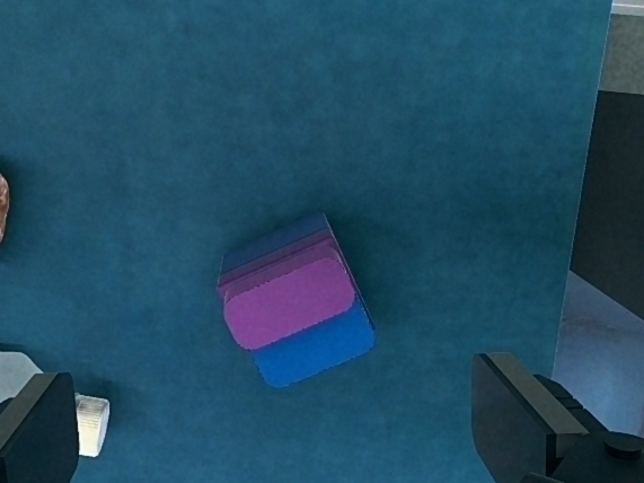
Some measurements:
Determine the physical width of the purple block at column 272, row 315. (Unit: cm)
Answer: 6.4 centimetres
